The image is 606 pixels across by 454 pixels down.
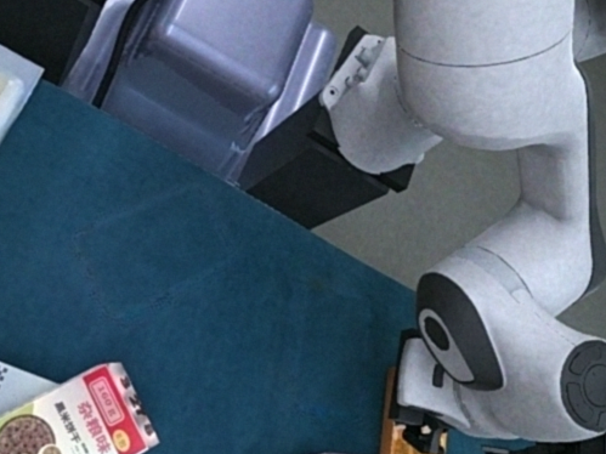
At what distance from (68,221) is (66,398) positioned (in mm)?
226

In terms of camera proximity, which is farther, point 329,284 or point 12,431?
point 329,284

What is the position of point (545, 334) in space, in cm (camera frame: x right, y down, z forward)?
(18.9, 8.4, 56.4)

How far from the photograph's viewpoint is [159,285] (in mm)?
863

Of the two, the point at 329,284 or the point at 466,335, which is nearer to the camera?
the point at 466,335

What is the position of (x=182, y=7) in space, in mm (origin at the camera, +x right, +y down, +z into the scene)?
(-162, -296, 934)

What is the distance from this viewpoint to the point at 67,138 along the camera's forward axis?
0.849 meters

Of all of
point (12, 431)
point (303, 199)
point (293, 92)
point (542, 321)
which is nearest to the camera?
point (542, 321)

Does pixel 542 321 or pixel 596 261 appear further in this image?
pixel 596 261

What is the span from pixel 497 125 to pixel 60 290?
555mm

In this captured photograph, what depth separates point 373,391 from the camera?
0.973 meters

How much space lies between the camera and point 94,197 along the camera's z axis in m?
0.849

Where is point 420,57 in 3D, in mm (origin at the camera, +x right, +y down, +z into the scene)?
(73, -106, 442)

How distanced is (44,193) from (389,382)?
52.3 cm

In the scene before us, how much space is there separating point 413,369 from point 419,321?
72 mm

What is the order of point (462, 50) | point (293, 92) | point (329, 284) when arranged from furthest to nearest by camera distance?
point (293, 92)
point (329, 284)
point (462, 50)

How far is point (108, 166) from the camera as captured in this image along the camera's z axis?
2.842 ft

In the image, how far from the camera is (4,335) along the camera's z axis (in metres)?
0.765

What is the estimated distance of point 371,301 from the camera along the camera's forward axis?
39.54 inches

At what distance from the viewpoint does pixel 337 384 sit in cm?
94.9

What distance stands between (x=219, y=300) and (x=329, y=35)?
81.1 centimetres

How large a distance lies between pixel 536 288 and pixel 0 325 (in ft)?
1.837

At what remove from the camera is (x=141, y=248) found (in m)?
0.863
